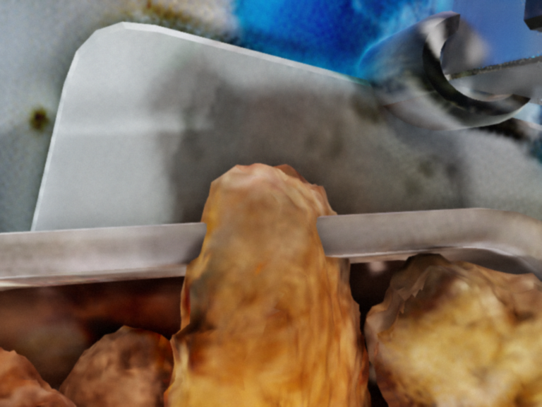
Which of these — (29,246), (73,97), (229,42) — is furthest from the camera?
(229,42)

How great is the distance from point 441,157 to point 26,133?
0.426ft

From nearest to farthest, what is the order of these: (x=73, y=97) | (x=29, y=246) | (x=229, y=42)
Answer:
(x=29, y=246) < (x=73, y=97) < (x=229, y=42)

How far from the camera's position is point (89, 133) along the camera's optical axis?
6.32 inches

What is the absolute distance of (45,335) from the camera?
16.2cm

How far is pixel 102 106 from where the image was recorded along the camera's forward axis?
161 mm

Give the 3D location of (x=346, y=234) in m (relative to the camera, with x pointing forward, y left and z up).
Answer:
(0.136, -0.018, -0.008)

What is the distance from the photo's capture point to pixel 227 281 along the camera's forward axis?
0.404 ft

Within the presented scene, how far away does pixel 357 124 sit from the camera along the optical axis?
176mm

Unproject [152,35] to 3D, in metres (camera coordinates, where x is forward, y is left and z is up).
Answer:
(0.161, 0.034, 0.048)

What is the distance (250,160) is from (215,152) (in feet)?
0.04

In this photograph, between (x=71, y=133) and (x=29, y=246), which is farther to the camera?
(x=71, y=133)

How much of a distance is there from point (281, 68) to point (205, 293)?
7.8cm

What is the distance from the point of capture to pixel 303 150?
0.17 m

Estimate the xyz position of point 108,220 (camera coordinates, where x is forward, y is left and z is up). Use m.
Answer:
(0.164, 0.047, -0.005)

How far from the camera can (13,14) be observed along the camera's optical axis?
16.4cm

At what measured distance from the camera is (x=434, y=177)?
18.3 cm

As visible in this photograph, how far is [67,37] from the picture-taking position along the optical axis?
16.8 centimetres

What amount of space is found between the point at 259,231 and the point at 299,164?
0.05m

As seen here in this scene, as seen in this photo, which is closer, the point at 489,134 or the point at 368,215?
the point at 368,215

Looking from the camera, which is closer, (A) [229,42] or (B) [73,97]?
(B) [73,97]

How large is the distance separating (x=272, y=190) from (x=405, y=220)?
0.04 m

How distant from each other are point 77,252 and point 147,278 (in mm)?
38
